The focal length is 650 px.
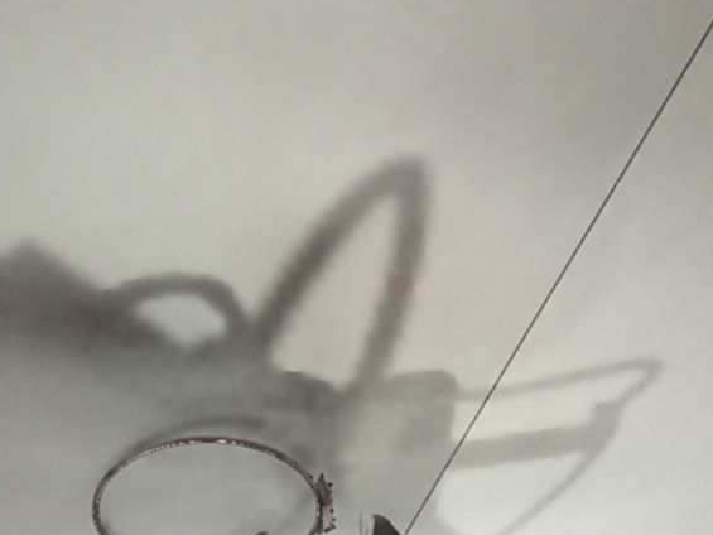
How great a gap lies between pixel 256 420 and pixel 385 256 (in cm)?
4.9

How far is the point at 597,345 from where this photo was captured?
154mm

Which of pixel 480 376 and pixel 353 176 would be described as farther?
pixel 480 376

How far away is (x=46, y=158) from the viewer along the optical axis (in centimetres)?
10.3

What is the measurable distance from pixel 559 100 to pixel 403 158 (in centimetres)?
3.0

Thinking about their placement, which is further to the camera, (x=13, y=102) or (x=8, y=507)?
(x=8, y=507)

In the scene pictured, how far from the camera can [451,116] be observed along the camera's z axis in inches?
4.47

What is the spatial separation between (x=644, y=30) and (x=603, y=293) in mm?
57

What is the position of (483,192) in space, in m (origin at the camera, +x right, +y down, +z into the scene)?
(0.024, -0.014, 0.124)

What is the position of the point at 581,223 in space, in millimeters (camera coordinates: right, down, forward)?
(46, -9, 133)

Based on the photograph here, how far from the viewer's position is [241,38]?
0.099 meters

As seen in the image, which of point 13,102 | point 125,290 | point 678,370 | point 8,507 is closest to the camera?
point 13,102

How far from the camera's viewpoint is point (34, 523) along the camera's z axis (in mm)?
148

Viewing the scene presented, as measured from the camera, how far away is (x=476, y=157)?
119mm

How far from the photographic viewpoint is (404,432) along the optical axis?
157 mm

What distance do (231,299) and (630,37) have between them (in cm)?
8.5

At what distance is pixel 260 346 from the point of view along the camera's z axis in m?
0.133
